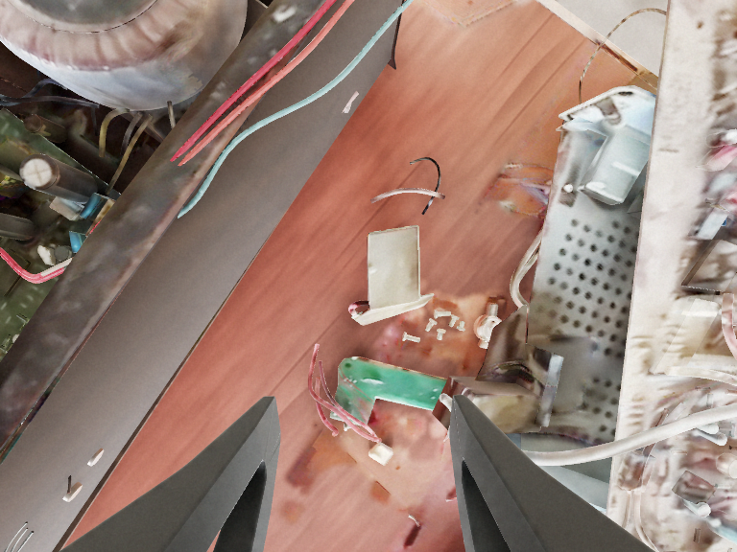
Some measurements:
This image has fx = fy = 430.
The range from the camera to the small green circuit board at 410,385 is 25.8 cm.
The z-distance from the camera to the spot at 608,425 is 22.7 cm.
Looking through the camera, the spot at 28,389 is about 10.9 cm away.
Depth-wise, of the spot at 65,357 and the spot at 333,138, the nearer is the spot at 65,357.
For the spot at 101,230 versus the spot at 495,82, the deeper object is the spot at 495,82.
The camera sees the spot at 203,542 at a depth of 6.4 cm.
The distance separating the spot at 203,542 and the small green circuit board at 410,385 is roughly 20.1 cm.
